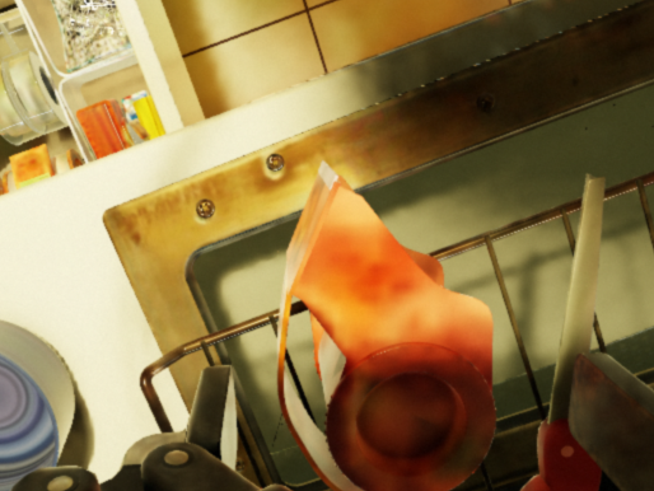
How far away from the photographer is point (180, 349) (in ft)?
0.735

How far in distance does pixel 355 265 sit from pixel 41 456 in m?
0.292

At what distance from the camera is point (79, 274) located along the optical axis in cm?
34.9

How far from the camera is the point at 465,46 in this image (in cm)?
34.3

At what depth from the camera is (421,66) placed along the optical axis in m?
0.343

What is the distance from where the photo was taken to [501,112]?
28.6cm

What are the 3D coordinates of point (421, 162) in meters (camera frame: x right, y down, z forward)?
(0.040, -0.036, 0.287)

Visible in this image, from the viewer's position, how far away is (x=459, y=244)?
22.6cm

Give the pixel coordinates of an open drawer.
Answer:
(149,26)

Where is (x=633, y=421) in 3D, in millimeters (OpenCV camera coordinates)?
(61, 36, 134)

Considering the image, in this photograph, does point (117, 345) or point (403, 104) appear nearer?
point (403, 104)

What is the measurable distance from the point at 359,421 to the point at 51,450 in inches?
10.09

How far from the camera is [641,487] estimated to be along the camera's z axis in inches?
5.17

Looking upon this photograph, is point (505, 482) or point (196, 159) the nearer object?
point (505, 482)

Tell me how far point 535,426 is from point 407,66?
191 millimetres

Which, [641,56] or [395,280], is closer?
[395,280]

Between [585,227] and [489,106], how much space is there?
0.083m

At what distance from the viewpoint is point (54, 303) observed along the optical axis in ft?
1.153
